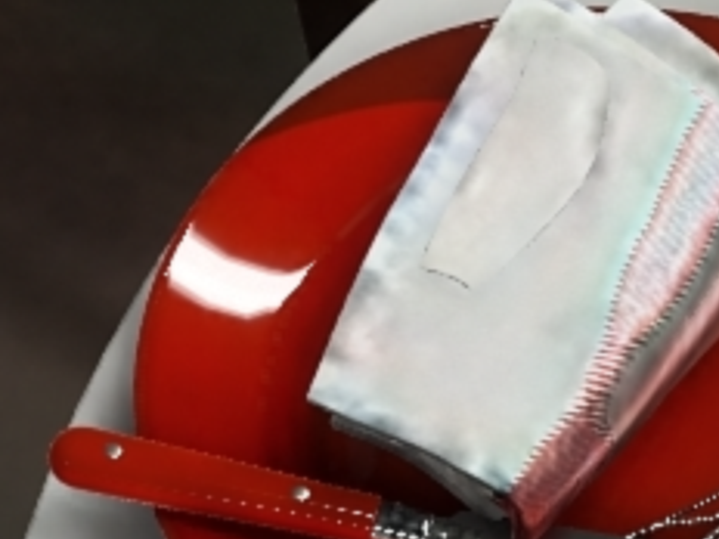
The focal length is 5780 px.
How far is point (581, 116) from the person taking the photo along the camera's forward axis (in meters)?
1.56

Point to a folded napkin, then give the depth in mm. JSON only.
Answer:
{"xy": [646, 140], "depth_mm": 1566}

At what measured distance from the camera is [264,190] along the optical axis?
157.6 centimetres

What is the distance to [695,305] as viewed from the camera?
154.4cm

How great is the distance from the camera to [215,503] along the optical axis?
1.50 meters

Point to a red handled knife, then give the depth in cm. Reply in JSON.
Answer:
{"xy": [401, 528], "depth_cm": 150.3}

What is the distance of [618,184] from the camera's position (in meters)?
1.56

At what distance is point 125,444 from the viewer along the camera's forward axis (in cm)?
150.8

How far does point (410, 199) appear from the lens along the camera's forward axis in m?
1.55

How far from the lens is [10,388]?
8.076ft

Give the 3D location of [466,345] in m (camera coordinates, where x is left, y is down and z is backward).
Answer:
(-0.028, 0.020, -1.517)
